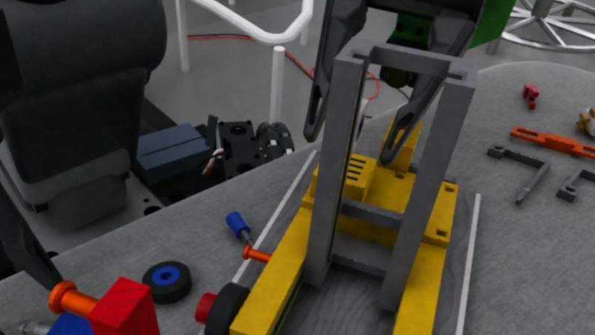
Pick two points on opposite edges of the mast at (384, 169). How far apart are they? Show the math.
True size ≈ 4.7 cm
Edge pixels: (321, 148), (439, 187)
Size in pixels = √((439 − 321)² + (187 − 148)²) = 124 px
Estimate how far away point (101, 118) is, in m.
0.488
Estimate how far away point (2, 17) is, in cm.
14.1
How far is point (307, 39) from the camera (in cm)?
139.0
